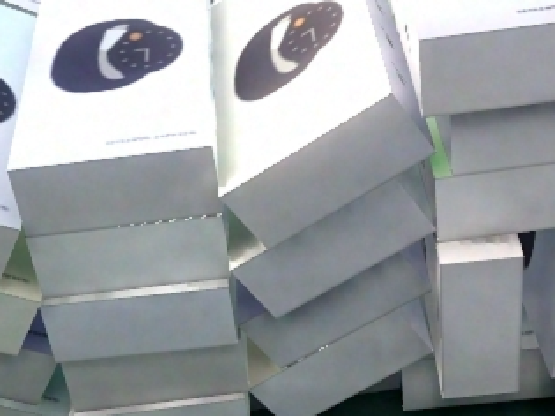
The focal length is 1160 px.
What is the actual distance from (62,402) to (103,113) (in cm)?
14.7

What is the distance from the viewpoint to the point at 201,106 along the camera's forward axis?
465 millimetres

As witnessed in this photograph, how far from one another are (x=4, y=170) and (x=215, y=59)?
0.372 ft

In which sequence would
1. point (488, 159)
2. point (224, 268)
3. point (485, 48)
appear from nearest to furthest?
point (485, 48) < point (488, 159) < point (224, 268)

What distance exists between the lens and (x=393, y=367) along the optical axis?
527 mm

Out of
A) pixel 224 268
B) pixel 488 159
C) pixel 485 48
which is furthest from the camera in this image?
pixel 224 268

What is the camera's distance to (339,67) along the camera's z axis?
0.460 meters

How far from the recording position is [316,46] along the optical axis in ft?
1.587

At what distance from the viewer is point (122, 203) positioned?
0.457 meters

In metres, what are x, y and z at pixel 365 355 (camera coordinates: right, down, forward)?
(0.040, 0.066, 0.521)

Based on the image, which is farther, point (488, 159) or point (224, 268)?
point (224, 268)

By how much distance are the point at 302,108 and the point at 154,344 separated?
0.406ft

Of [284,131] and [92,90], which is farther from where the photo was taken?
[92,90]

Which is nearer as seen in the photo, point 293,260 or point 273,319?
point 293,260

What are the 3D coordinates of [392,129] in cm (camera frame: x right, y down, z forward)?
(4.3, -3.0, 43.5)

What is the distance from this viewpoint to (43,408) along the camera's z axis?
0.529 m

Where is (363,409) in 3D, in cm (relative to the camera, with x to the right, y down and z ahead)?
(4.2, 9.8, 56.4)

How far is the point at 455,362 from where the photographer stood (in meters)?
0.497

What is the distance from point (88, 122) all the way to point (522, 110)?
17.1cm

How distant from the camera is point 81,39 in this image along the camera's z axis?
1.698ft

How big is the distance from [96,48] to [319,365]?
0.173 metres

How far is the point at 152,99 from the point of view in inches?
18.61
